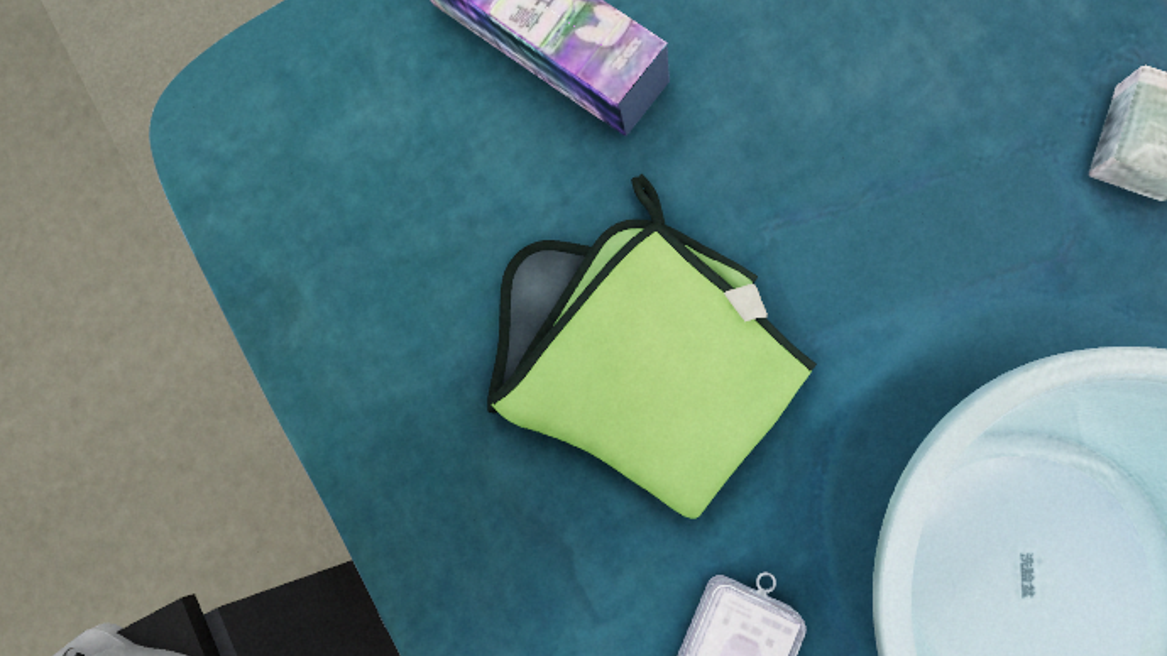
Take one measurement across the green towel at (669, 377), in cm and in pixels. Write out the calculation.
Real size ≈ 20.3 cm
Endpoints: (517, 253), (754, 447)
Apparent size = √((754 − 517)² + (447 − 253)²) = 306 px
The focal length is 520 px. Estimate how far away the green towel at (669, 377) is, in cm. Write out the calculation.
Depth = focal length × real size / apparent size = 520 × 20.3 / 306 = 34.5 cm
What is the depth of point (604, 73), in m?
0.335
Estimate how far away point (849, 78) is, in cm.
37.6
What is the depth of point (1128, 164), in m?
0.342
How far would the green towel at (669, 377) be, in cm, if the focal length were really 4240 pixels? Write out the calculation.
Depth = focal length × real size / apparent size = 4240 × 20.3 / 306 = 281.3 cm
